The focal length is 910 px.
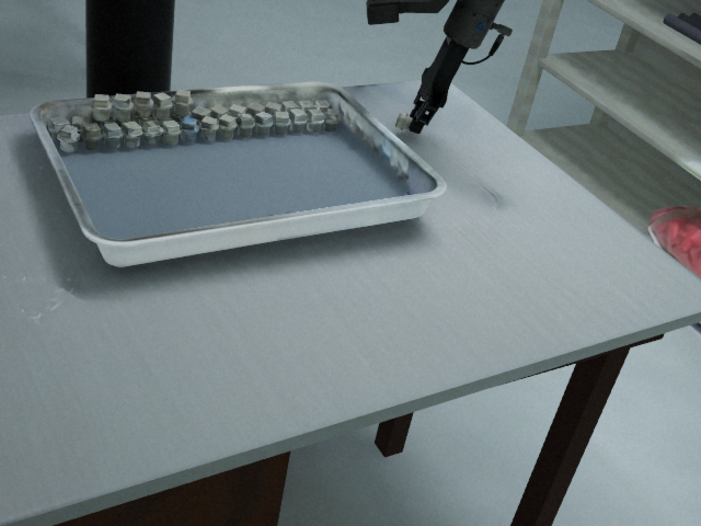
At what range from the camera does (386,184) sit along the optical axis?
1.191m

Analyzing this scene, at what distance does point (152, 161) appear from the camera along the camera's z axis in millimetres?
1160

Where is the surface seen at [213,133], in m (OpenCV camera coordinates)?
(-0.182, -0.172, 1.218)

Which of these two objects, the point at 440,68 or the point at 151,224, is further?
the point at 440,68

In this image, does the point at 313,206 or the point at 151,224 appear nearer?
the point at 151,224

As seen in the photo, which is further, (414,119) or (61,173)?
(414,119)

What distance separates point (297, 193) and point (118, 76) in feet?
1.381

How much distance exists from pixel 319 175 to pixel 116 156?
0.256 meters

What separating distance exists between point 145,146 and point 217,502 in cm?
46.4

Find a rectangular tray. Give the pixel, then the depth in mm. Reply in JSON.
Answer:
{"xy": [193, 181], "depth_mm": 1133}

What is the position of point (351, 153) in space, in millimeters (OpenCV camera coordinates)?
(1, -150, 1253)

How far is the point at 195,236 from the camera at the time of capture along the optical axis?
0.956m

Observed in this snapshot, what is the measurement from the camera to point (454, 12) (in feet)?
4.015

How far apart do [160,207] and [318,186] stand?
0.204 m

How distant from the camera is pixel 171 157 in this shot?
1175 millimetres

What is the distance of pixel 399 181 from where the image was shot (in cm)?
118.4

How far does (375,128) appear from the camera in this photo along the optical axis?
123.3 cm

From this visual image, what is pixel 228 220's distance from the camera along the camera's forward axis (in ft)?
3.507
